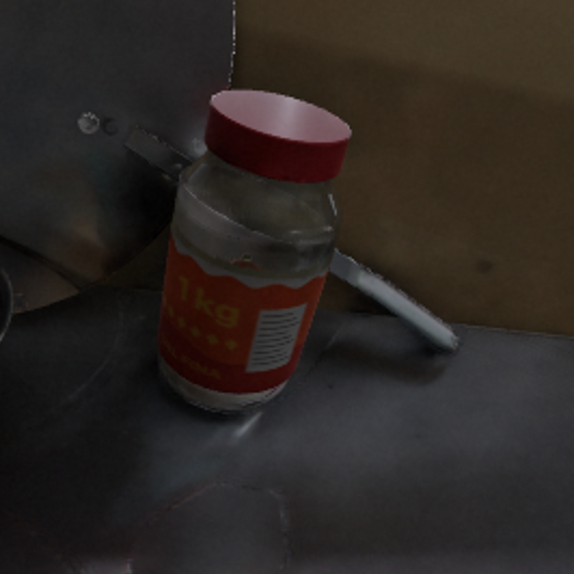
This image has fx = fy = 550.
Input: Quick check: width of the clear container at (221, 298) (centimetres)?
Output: The width of the clear container at (221, 298) is 8.8 centimetres.
